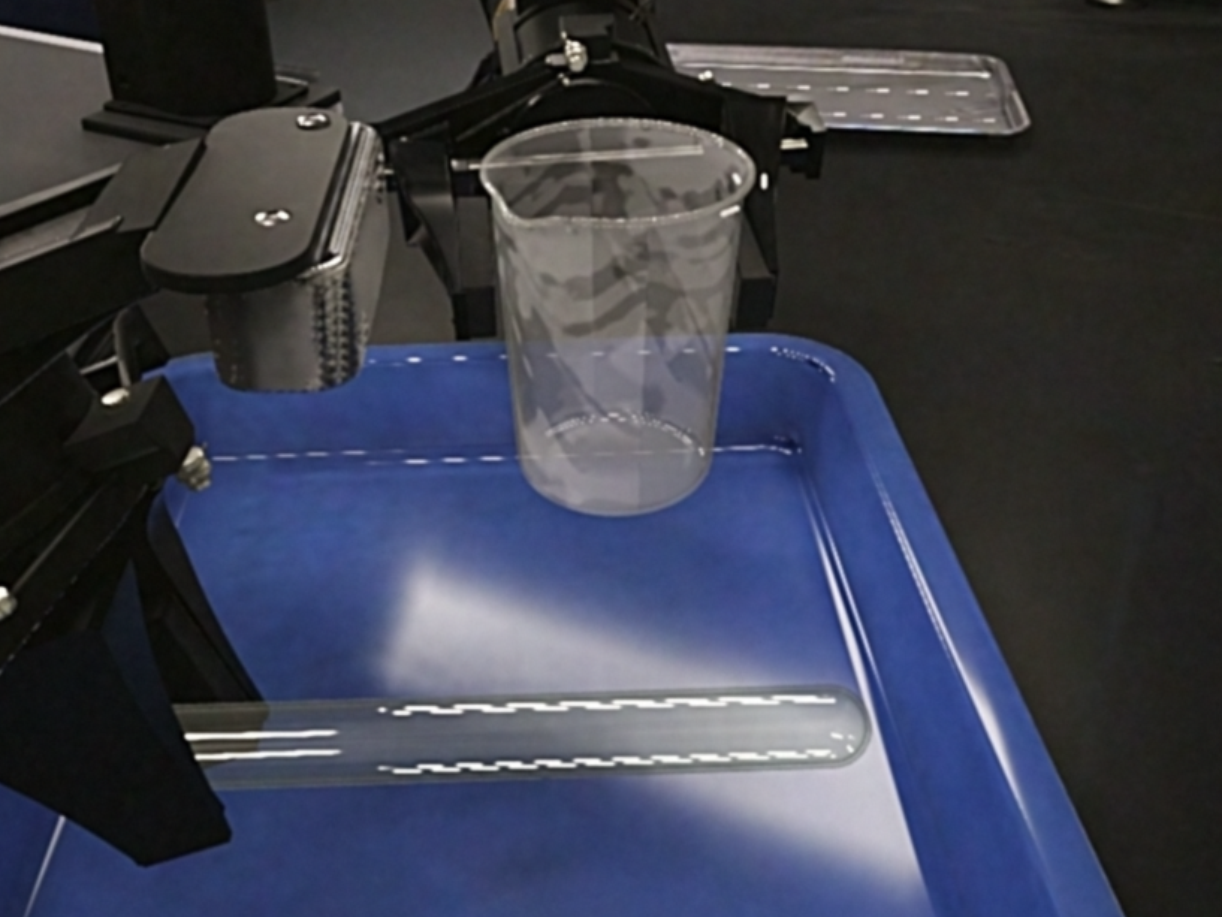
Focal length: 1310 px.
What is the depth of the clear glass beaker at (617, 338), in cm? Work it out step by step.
Actual size ≈ 12.2 cm
Endpoints: (617, 118), (617, 515)
Apparent size = 515 − 118 = 397 px
Distance = focal length × actual size ÷ apparent size = 1310 × 12.2 ÷ 397 = 40.3 cm
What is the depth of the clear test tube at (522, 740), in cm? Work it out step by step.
Actual size ≈ 1.8 cm
Endpoints: (521, 694), (524, 779)
Apparent size = √((524 − 521)² + (779 − 694)²) = 85 px
Distance = focal length × actual size ÷ apparent size = 1310 × 1.8 ÷ 85 = 27.7 cm
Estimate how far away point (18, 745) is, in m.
0.253
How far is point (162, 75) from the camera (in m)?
0.746
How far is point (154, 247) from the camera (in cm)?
20.6
